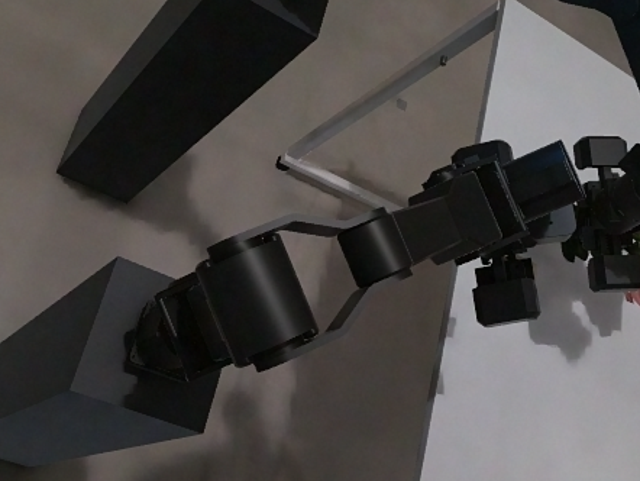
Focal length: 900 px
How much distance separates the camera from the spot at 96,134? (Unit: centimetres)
149 cm
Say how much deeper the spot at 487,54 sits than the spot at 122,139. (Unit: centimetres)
84 cm
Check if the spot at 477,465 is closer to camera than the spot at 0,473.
yes
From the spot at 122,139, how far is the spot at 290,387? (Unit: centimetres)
62 cm
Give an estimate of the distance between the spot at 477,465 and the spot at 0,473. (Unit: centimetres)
84 cm
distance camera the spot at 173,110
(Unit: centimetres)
136 cm
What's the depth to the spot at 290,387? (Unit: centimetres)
181 cm
